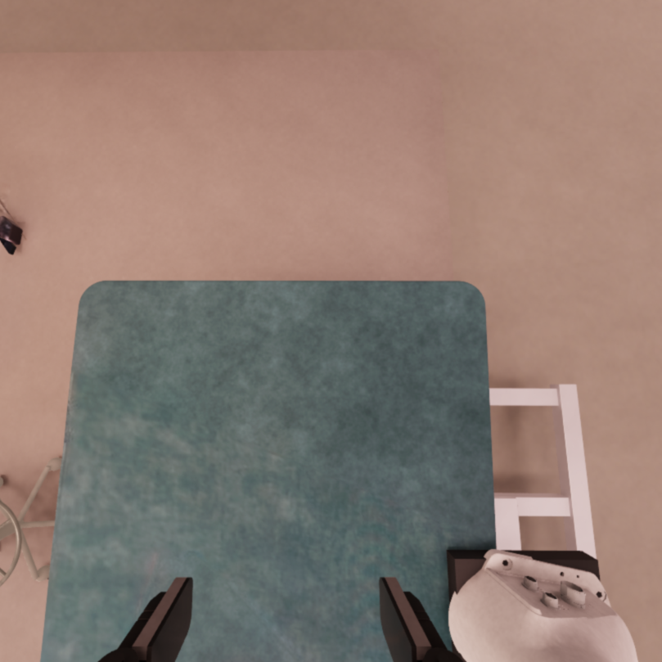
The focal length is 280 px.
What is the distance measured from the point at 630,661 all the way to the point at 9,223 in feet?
6.739

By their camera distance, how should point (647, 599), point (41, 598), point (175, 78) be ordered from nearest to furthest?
point (41, 598)
point (647, 599)
point (175, 78)

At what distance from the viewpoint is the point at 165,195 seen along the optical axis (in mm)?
1247

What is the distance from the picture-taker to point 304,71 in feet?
4.782

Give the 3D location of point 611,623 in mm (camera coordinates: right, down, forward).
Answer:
(325, 352, 355)

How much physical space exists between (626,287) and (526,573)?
58.35 inches

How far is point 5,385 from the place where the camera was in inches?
39.09

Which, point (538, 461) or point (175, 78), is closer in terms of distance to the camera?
point (538, 461)

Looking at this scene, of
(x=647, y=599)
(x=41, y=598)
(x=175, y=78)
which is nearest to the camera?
(x=41, y=598)

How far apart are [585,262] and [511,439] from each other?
0.845 meters

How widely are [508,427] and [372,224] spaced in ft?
3.362

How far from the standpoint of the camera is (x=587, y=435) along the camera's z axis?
125.8 centimetres

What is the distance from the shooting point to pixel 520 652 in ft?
1.023

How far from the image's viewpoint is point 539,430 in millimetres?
1239

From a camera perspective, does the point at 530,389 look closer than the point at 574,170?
Yes

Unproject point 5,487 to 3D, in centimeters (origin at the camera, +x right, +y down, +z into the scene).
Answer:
(-132.1, 63.3, 91.7)

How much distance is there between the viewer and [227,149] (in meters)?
1.329

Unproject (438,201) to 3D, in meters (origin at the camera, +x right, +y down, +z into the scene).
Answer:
(0.449, -0.564, 1.396)

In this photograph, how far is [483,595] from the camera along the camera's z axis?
37.8 cm

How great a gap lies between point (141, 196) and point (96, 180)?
0.754ft

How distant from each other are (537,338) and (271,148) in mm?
1443

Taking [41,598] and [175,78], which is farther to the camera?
[175,78]

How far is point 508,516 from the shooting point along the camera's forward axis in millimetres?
977
